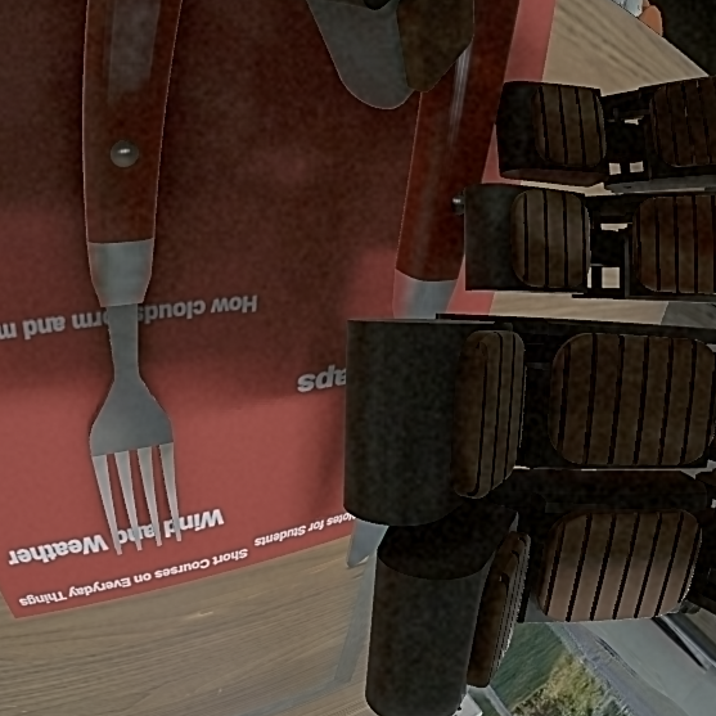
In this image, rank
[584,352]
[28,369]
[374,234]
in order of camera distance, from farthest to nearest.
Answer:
[374,234] → [28,369] → [584,352]

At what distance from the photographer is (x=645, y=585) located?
6.3 centimetres

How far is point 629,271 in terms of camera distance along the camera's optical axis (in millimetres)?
89

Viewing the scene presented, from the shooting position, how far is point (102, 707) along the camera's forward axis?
0.736 feet

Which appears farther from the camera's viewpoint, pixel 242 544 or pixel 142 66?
pixel 242 544

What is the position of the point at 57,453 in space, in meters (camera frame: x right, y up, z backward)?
(-0.075, -0.023, -0.113)

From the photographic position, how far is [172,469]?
5.12 inches

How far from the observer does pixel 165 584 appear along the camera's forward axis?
15.4 cm

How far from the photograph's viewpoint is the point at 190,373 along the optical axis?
12.4 cm

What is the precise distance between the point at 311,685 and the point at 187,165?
1.193 ft

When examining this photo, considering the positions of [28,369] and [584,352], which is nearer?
[584,352]

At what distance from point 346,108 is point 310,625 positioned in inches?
10.86

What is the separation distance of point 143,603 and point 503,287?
0.206 m

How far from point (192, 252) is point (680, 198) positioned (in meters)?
0.100

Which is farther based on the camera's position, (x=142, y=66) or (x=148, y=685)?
(x=148, y=685)

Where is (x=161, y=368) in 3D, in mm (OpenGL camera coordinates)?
(-47, -2, -119)

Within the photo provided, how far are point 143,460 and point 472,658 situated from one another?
102 millimetres

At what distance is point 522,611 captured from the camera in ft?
0.223

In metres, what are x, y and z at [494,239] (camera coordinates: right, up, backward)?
(0.024, 0.021, -0.088)

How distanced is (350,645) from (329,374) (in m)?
0.261

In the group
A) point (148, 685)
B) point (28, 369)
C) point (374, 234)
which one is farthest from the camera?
point (148, 685)

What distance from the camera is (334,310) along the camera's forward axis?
0.450 ft

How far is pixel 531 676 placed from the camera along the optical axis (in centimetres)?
60.5
